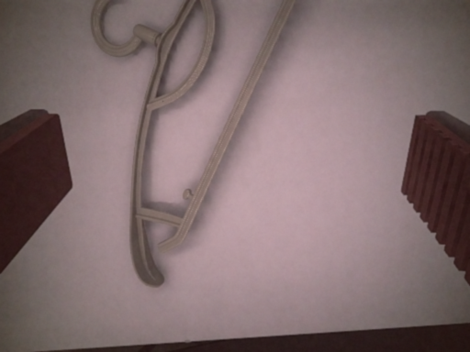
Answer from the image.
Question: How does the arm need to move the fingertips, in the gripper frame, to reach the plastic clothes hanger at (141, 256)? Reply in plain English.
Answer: About 3.7 in left, 7.9 in down and 8.4 in forward.

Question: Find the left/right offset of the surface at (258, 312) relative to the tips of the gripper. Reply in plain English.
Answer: It's 0.7 in right.

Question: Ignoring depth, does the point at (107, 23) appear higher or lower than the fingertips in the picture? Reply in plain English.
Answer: The point at (107, 23) is higher in the picture.

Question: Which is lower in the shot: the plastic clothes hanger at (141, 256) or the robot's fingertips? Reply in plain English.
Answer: In the shot, the plastic clothes hanger at (141, 256) appears lower than the robot's fingertips.

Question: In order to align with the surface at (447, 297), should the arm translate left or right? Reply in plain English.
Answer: From what I can see, right.

